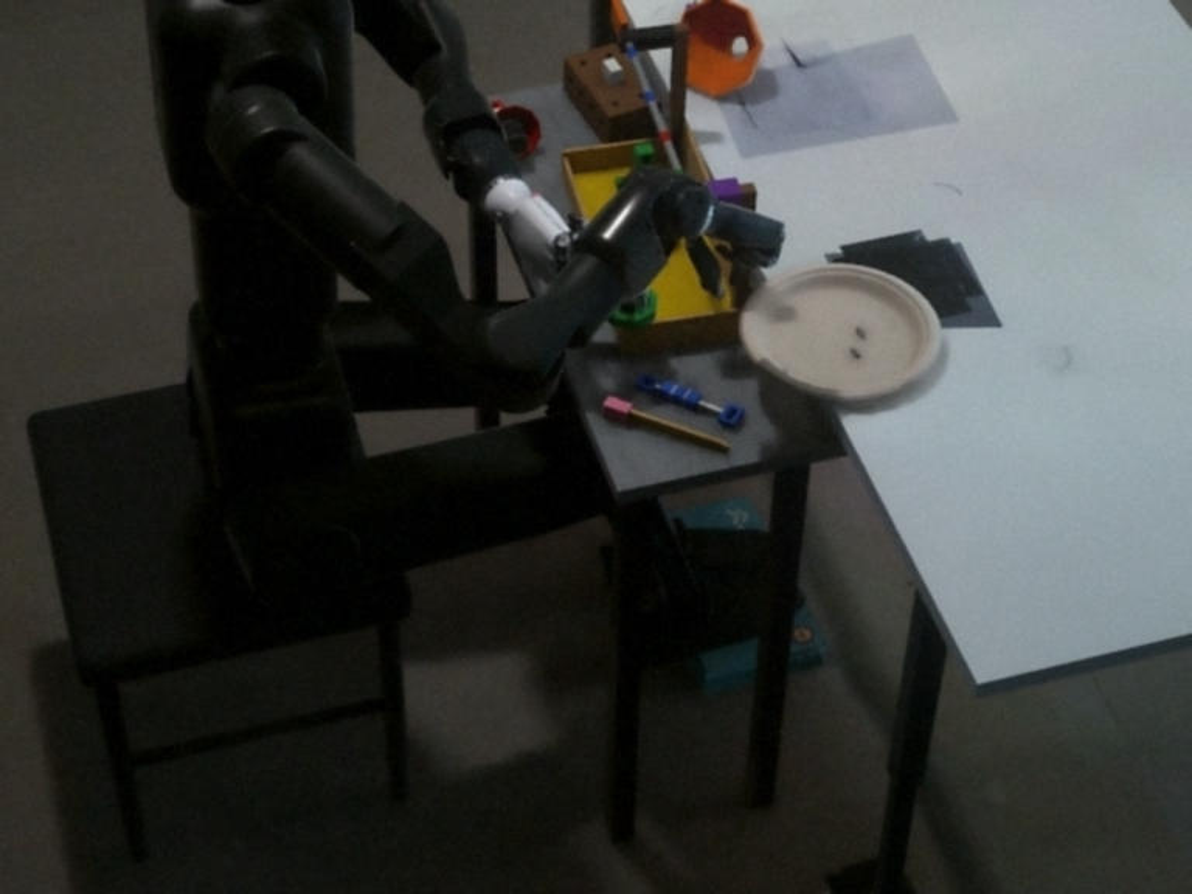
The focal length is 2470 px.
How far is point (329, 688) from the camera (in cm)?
333.1
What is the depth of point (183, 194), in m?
2.58
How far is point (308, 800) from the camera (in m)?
3.20
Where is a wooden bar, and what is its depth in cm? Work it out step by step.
Position in the image: (665, 427)
Edge pixels: (602, 405), (729, 451)
Span in pixels = √((729 − 602)² + (451 − 405)²) = 135 px
True span ≈ 14.9 cm
Depth = focal length × true span ÷ span in pixels = 2470 × 14.9 ÷ 135 = 272.6 cm
